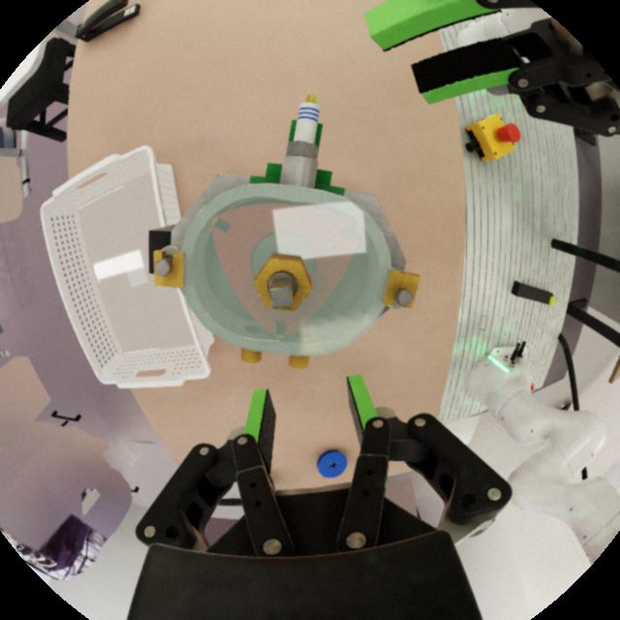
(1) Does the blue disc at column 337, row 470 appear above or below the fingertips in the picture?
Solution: Below
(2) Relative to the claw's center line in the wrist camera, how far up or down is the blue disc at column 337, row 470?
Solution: Down: 14.6 inches
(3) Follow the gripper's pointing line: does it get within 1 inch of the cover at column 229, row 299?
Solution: No
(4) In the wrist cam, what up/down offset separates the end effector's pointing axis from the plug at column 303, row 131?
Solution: Up: 6.1 inches
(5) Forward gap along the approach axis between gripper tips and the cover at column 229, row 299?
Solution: About 0.4 inches
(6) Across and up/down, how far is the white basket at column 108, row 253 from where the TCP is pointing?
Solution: Left: 11.9 inches; up: 3.3 inches
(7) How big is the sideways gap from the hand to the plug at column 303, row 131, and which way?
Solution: Left: 0.1 inches
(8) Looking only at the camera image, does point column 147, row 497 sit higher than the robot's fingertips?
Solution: No
